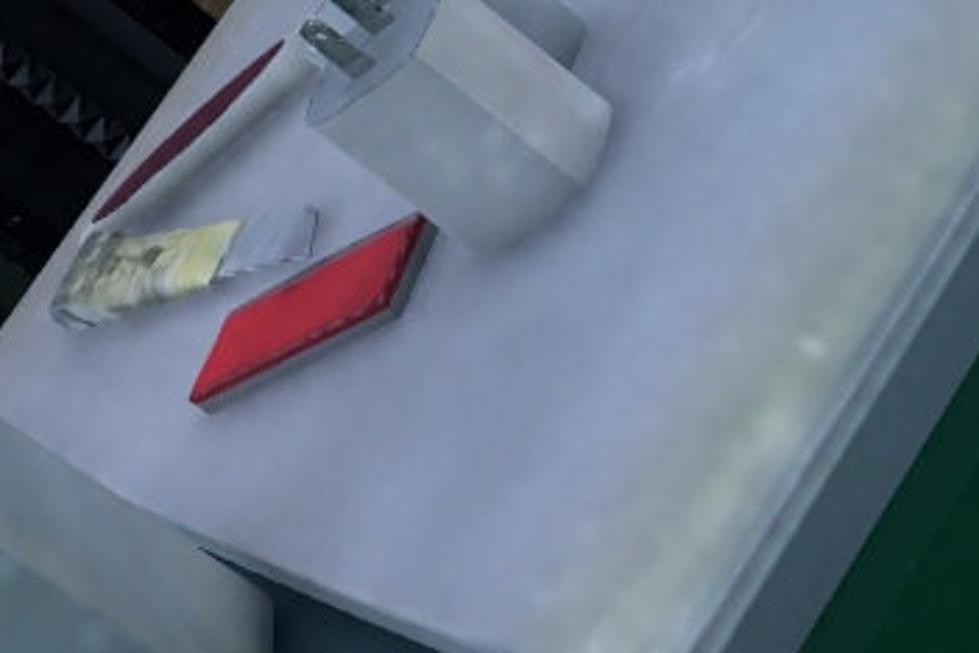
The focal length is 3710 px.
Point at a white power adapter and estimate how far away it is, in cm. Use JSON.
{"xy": [514, 121], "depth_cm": 73.5}
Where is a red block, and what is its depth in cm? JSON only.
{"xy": [294, 333], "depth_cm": 80.0}
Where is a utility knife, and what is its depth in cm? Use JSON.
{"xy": [107, 294], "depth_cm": 91.4}
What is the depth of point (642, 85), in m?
0.752
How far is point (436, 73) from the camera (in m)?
0.729
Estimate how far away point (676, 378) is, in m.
0.654
